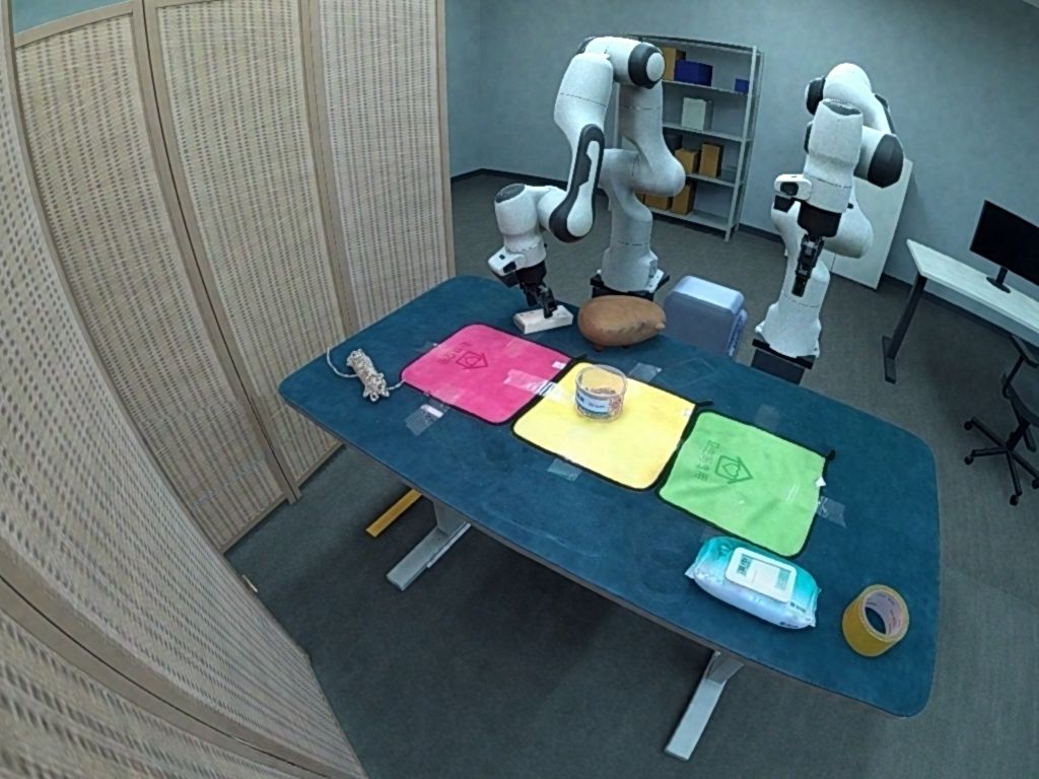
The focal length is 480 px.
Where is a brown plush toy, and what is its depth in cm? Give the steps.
Location: (614, 330)
Endpoints: (578, 326), (665, 316)
Apparent span = sqrt((665 - 578)^2 + (326 - 316)^2) = 88 px
Actual span: about 20.8 cm
Distance = focal length * actual span / apparent span = 480 * 20.8 / 88 = 113.5 cm
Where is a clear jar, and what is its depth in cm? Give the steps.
Location: (604, 410)
Endpoints: (575, 403), (621, 409)
Apparent span = sqrt((621 - 575)^2 + (409 - 403)^2) = 46 px
Actual span: about 9.0 cm
Distance = focal length * actual span / apparent span = 480 * 9.0 / 46 = 93.9 cm
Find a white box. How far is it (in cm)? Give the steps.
Location: (533, 325)
Endpoints: (516, 324), (572, 313)
Apparent span = sqrt((572 - 516)^2 + (324 - 313)^2) = 57 px
Actual span: about 14.2 cm
Distance = focal length * actual span / apparent span = 480 * 14.2 / 57 = 119.6 cm
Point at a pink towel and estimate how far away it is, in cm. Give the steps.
Location: (491, 367)
Endpoints: (403, 384), (569, 365)
Apparent span = sqrt((569 - 403)^2 + (384 - 365)^2) = 167 px
Actual span: about 36.0 cm
Distance = focal length * actual span / apparent span = 480 * 36.0 / 167 = 103.5 cm
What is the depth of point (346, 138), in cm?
136.0
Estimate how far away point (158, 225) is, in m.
0.918
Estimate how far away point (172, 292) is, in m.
1.023
